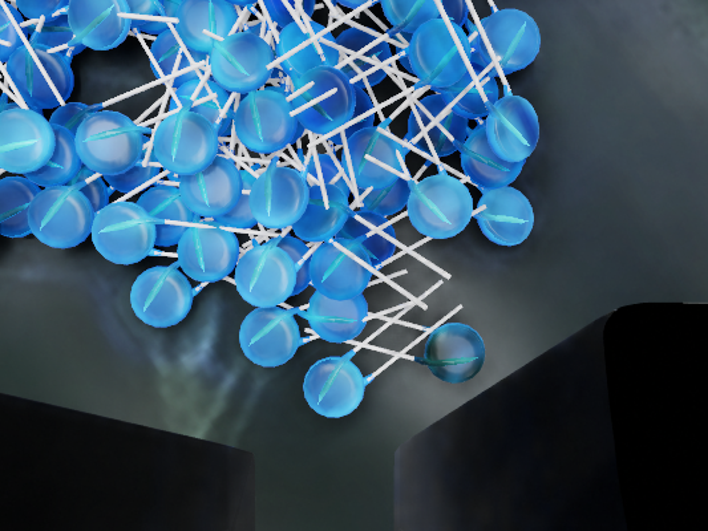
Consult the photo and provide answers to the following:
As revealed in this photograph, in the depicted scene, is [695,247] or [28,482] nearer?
[28,482]

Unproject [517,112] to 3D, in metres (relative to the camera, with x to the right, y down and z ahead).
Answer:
(0.033, -0.031, 0.120)

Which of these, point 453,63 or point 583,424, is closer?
point 583,424

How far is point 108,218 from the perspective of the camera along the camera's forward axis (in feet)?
0.420

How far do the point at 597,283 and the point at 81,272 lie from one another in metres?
0.118

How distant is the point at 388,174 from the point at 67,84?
7.4cm

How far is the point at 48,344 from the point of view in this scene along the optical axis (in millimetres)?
137

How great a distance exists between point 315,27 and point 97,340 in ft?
0.279

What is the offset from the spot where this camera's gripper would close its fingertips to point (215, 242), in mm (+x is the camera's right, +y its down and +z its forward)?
(-26, -39, 43)

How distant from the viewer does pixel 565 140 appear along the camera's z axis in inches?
5.29

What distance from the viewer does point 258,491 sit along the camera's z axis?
0.137 m

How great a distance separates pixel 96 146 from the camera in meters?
0.127

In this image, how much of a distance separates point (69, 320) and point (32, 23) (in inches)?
2.57

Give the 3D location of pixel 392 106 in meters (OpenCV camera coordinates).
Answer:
(0.009, -0.036, 0.135)

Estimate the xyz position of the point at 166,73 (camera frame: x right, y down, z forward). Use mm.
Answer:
(-41, -42, 132)

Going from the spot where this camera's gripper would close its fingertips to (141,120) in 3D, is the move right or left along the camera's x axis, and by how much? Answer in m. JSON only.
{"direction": "left", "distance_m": 0.043}

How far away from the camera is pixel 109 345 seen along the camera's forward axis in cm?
13.7

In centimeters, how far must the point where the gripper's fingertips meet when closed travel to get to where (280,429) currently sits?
5.2

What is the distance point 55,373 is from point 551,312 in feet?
0.376

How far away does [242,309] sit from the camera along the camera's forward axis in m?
0.136

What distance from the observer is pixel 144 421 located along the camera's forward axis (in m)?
0.137

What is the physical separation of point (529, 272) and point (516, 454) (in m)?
0.115

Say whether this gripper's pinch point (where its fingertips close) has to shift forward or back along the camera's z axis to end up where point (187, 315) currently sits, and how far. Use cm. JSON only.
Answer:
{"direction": "forward", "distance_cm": 5.0}

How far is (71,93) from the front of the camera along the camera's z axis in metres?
0.137
